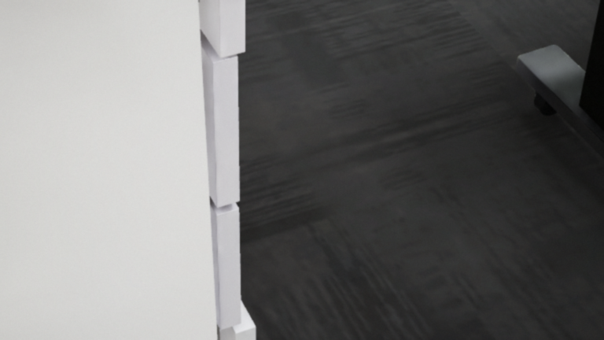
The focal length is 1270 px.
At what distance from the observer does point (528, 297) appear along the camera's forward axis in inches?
64.08

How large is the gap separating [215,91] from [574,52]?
48.86 inches

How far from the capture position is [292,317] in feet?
5.240

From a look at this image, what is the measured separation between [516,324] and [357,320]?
200mm

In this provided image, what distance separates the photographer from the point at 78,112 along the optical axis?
0.847 meters

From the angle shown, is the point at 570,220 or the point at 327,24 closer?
the point at 570,220

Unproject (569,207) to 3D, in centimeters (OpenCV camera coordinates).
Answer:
(37.0, 5.2, 175.5)

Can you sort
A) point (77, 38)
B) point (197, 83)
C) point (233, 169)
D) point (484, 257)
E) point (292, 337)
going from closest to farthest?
point (77, 38) → point (197, 83) → point (233, 169) → point (292, 337) → point (484, 257)

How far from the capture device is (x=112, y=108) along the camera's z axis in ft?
2.812

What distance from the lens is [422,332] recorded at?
1.582 meters

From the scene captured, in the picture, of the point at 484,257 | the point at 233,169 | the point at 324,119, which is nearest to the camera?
the point at 233,169

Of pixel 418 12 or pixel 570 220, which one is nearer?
pixel 570 220

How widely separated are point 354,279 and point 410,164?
243 mm

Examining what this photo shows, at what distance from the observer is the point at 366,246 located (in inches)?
66.63

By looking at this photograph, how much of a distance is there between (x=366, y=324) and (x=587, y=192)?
0.404 meters

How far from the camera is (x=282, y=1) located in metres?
2.118

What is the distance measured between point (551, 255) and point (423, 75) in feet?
1.360

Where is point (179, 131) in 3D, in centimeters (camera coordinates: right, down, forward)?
(-8.7, -2.7, 89.7)

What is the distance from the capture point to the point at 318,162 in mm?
1817

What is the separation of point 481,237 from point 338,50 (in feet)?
1.497

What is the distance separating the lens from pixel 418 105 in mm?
1917

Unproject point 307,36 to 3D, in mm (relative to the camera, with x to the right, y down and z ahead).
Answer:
(10, -215, 2046)
